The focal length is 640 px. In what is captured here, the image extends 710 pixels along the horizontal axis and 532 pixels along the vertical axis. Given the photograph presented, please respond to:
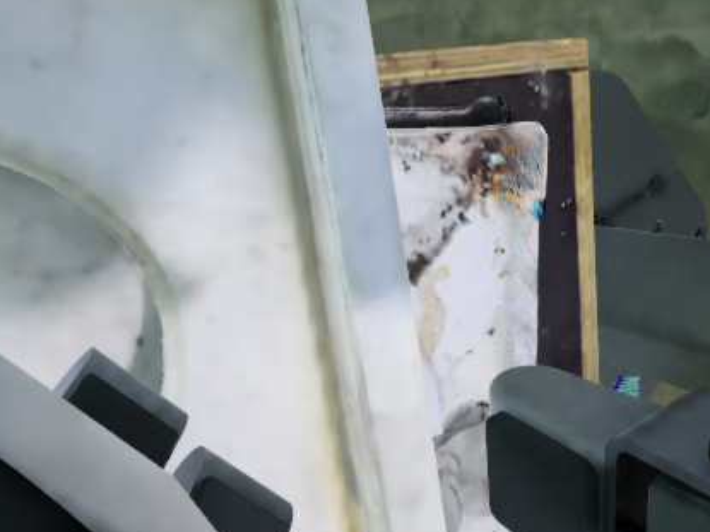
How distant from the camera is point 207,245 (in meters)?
0.22

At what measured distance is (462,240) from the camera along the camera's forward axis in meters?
0.39

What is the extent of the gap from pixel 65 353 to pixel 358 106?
6.64 inches

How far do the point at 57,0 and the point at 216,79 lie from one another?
52 millimetres

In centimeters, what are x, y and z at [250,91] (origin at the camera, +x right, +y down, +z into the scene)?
(-3.7, -6.1, 22.3)

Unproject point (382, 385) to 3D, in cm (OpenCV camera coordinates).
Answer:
(0.8, 3.5, 18.7)

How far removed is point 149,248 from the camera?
0.21 metres

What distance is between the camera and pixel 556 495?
99mm

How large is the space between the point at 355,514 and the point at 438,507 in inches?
2.26

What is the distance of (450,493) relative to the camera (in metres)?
0.40

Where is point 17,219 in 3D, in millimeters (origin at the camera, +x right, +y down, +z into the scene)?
(-134, -18, 252)

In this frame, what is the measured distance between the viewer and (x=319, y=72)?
0.563 ft

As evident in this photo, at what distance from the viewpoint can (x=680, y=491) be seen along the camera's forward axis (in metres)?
0.08

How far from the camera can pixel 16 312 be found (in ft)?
0.83

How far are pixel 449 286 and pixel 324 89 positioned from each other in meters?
0.23

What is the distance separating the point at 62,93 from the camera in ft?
0.64
